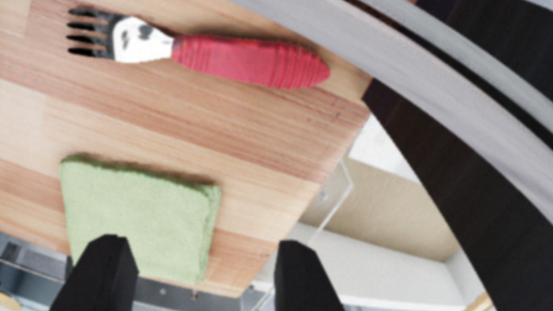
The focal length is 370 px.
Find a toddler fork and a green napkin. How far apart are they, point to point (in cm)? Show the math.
Toddler fork: at (248, 68), depth ≈ 17.1 cm
Green napkin: at (167, 207), depth ≈ 22.4 cm
Gap in the image plane ≈ 9.1 cm
Depth gap = 22.4 - 17.1 = 5.3 cm
Straight-line distance = √(gap in the image plane² + depth gap²) = √(9.1² + 5.3²) = 10.5 cm
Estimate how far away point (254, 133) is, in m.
0.21
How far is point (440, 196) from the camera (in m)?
0.12
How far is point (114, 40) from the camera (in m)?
0.17
